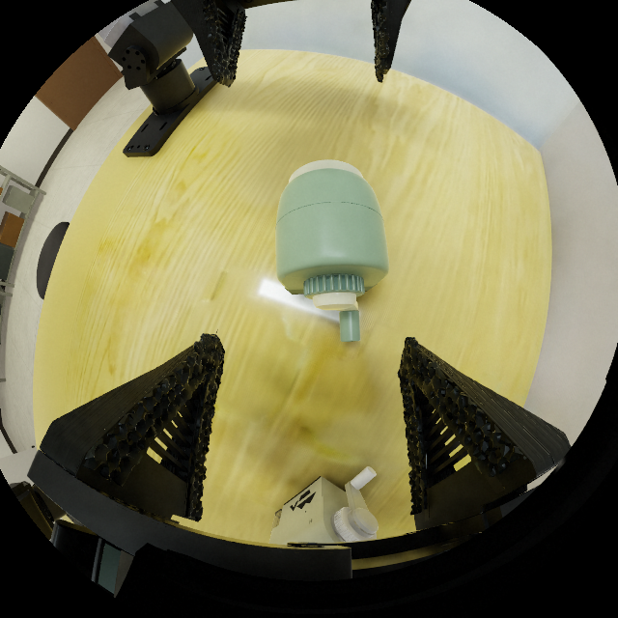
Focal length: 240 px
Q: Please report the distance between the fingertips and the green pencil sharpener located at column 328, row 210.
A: 6.2 cm
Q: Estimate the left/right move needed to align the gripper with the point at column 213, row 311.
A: left: 7.8 cm
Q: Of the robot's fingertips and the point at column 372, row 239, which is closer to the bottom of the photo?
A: the robot's fingertips
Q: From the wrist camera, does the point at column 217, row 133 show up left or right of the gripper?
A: left
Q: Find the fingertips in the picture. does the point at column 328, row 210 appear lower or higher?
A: higher
